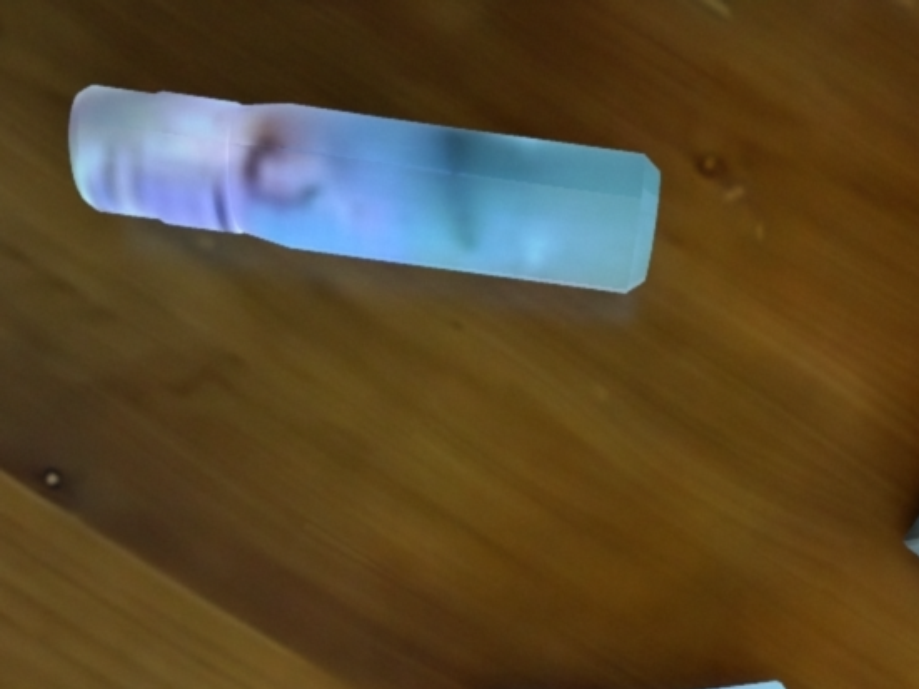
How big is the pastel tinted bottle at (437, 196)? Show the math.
Actual size: about 16.2 cm
Edge pixels: (68, 144), (655, 227)
Size in the image = sqrt((655 - 68)^2 + (227 - 144)^2) = 593 px
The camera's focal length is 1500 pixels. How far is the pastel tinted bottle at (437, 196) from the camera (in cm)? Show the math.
Depth = focal length * actual size / size in the image = 1500 * 16.2 / 593 = 41.0 cm
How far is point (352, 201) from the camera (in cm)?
41.7
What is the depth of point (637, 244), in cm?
42.3
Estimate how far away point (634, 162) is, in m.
0.424
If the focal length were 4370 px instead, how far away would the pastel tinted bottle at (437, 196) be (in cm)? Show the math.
Depth = focal length * actual size / size in the image = 4370 * 16.2 / 593 = 119.4 cm
